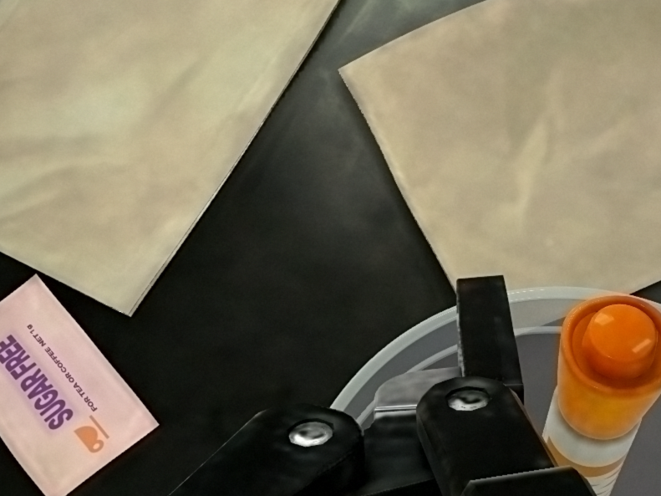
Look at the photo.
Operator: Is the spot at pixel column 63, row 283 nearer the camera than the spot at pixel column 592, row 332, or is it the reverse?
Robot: The spot at pixel column 592, row 332
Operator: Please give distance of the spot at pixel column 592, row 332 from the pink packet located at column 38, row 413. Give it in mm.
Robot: ~182 mm
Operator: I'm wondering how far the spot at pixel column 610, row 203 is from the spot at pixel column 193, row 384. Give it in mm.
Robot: ~133 mm
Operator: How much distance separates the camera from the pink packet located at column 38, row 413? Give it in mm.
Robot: ~301 mm
